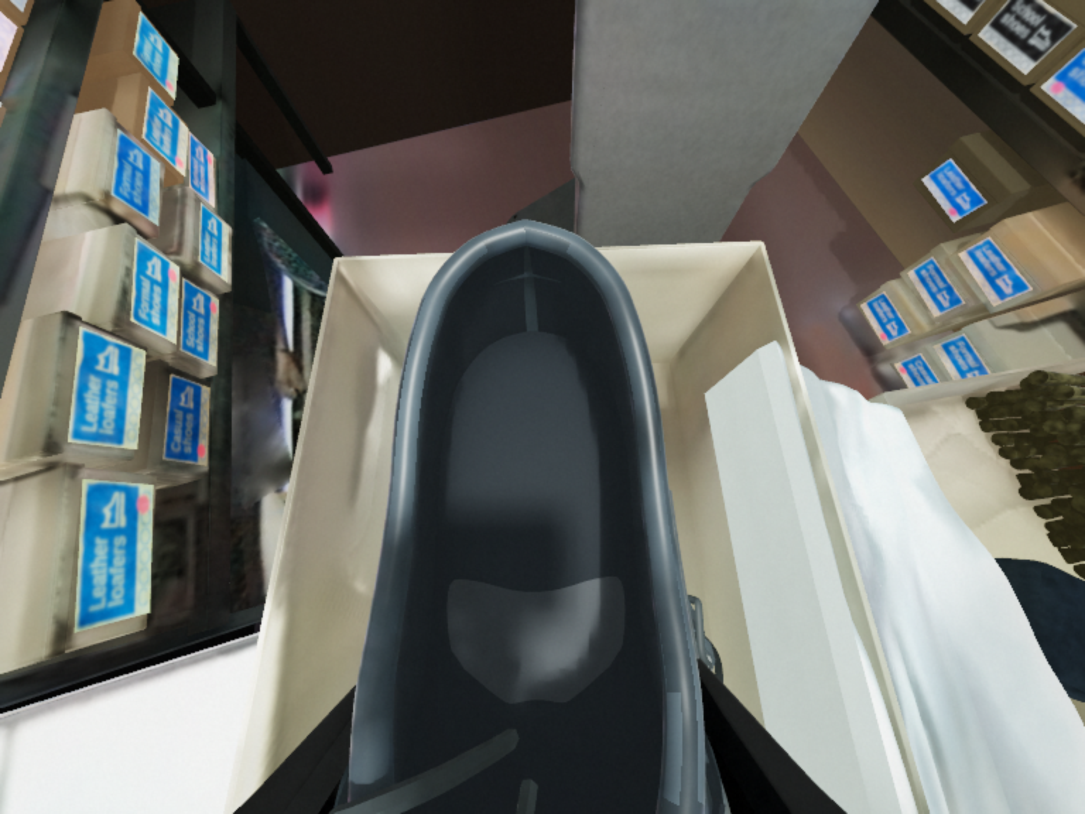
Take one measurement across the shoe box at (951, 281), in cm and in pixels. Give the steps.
Real size ≈ 17.8 cm
Edges: (940, 243), (962, 315)
Size in pixels = √((962 - 940)² + (315 - 243)²) = 75 px
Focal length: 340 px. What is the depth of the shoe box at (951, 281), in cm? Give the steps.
Depth = focal length × real size / size in pixels = 340 × 17.8 / 75 = 80.7 cm
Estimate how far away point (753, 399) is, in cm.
11.7
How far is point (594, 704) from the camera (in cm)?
9.9
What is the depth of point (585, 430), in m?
0.121
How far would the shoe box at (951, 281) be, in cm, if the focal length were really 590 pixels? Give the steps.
Depth = focal length × real size / size in pixels = 590 × 17.8 / 75 = 140.0 cm
